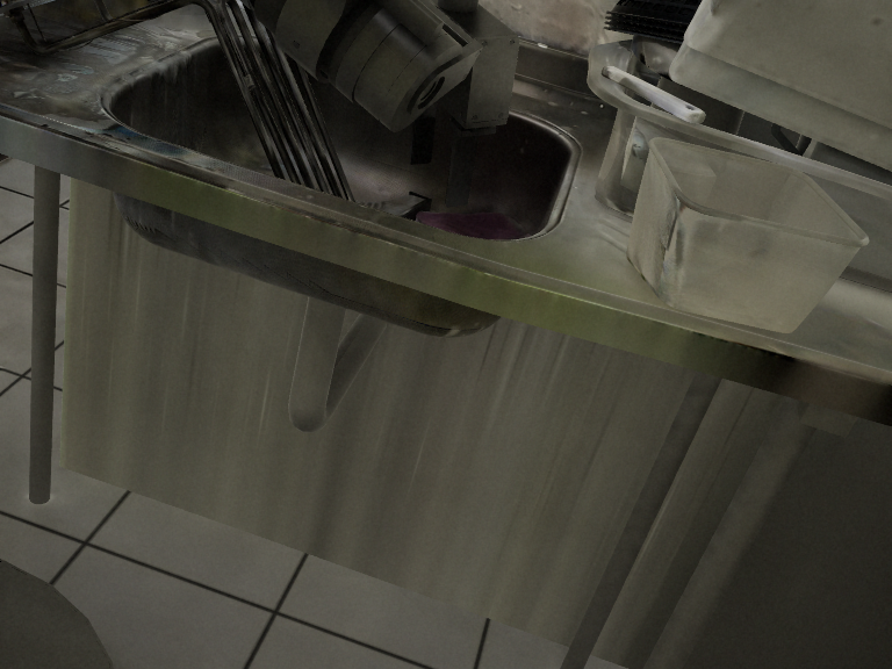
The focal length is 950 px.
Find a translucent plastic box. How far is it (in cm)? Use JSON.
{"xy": [706, 214], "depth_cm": 62.7}
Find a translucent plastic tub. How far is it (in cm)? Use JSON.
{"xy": [762, 101], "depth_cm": 79.0}
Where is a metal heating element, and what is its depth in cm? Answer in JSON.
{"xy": [243, 78], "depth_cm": 81.8}
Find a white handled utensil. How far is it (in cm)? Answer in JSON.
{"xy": [681, 107], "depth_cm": 77.8}
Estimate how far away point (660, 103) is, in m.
0.792
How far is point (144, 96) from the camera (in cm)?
88.6
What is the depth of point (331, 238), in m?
0.693
